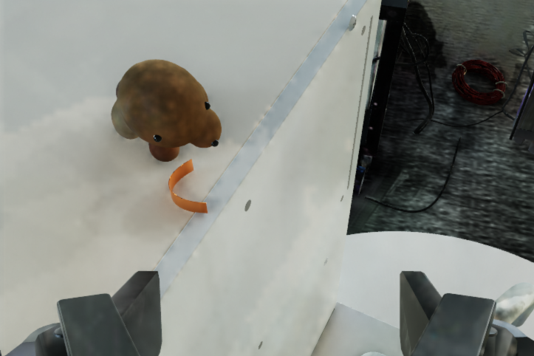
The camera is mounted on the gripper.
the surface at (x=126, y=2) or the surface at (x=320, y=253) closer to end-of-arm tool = surface at (x=126, y=2)
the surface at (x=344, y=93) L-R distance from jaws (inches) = right: 1.4
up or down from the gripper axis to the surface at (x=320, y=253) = down
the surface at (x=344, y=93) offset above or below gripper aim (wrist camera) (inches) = up: 1.9
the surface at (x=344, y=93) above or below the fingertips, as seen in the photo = above
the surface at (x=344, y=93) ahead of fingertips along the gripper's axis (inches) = 7.4
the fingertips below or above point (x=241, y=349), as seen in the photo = above
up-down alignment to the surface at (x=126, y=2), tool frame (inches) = up: 3.7
